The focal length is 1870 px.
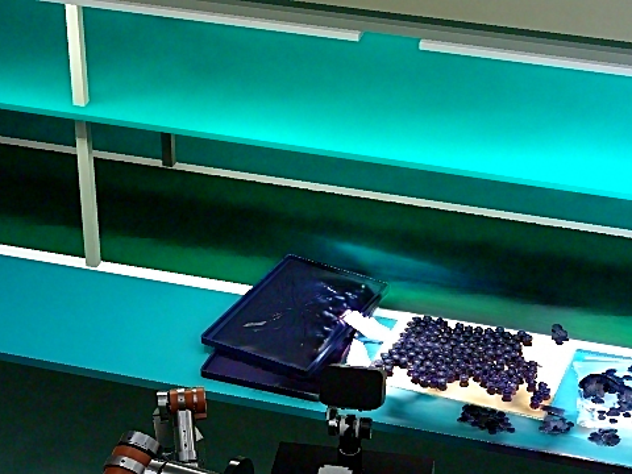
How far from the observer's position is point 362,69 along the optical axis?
184.56 inches

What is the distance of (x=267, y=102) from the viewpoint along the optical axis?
14.886 feet

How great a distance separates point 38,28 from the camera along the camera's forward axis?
4.898 metres

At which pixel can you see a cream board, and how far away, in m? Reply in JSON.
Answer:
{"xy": [523, 408], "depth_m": 4.246}

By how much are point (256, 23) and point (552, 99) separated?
0.911m

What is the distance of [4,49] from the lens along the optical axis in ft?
15.718

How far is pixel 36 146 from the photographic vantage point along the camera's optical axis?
5.309m

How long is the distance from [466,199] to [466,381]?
2.827 feet

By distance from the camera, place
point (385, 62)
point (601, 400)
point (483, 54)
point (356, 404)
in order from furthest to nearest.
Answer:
1. point (385, 62)
2. point (601, 400)
3. point (483, 54)
4. point (356, 404)

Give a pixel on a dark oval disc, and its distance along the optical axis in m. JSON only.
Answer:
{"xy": [608, 436], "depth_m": 4.157}

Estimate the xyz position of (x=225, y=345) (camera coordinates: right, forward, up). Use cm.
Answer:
(-21.2, 440.2, -25.5)

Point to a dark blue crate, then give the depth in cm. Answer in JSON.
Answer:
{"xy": [281, 263], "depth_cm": 471.2}

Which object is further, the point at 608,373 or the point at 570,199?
the point at 570,199

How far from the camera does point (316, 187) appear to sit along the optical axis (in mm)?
5107

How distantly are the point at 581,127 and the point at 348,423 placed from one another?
1.418 meters

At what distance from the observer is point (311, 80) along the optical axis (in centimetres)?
463.3

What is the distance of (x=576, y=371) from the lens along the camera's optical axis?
14.334 feet

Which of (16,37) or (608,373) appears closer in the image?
(608,373)

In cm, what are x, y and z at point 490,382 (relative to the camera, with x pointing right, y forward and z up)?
(40.0, 429.7, -33.3)

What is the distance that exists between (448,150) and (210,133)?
22.12 inches
